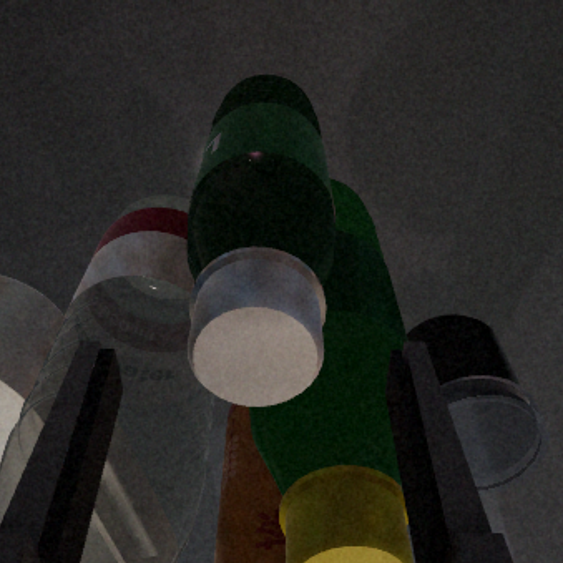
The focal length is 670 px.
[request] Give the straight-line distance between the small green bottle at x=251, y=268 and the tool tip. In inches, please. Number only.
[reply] 0.9
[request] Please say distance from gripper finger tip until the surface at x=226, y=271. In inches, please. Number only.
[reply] 1.0
